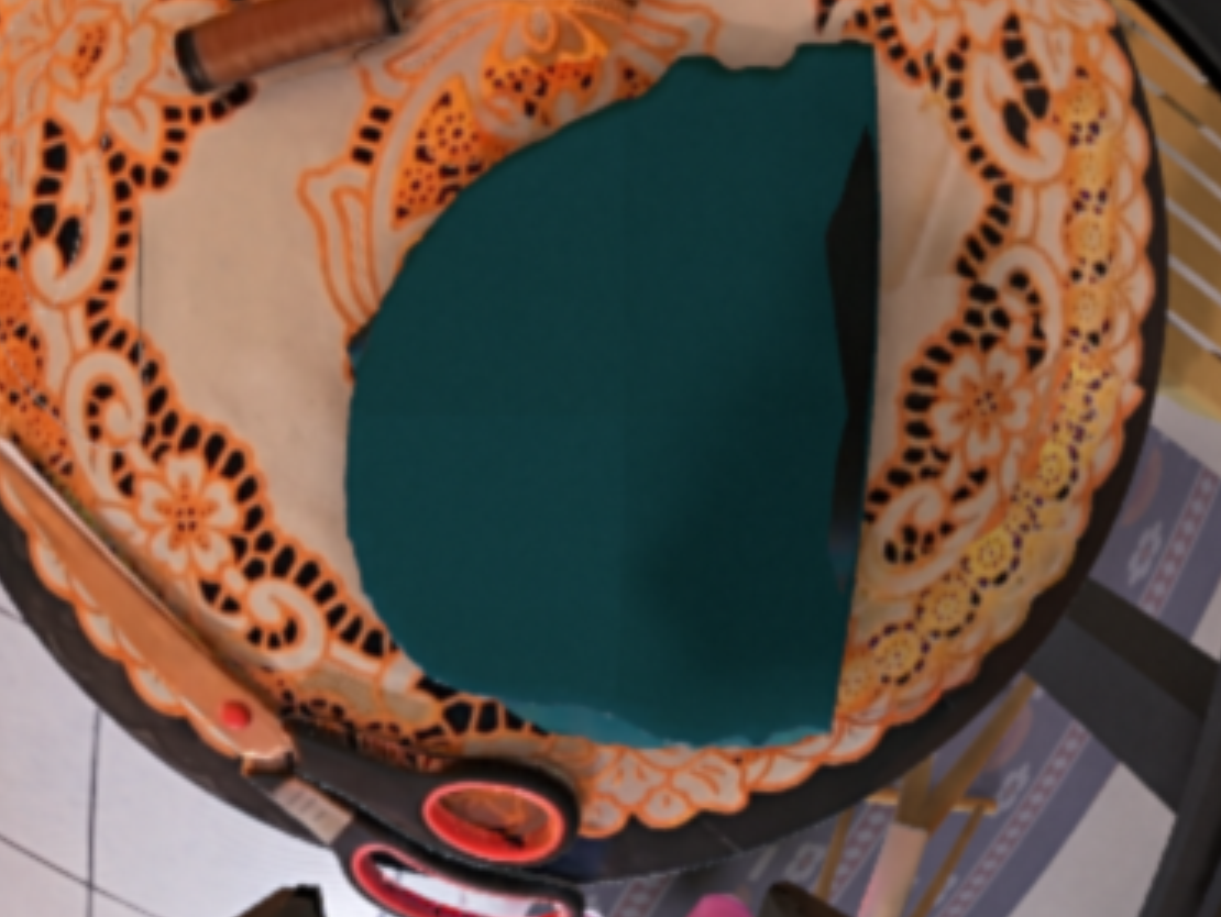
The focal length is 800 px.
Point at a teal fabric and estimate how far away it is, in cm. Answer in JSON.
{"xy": [612, 347], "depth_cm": 19.5}
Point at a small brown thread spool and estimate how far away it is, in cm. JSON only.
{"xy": [288, 34], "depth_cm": 16.5}
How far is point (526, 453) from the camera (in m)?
0.205
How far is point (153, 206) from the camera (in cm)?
19.6
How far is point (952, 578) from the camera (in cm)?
23.0
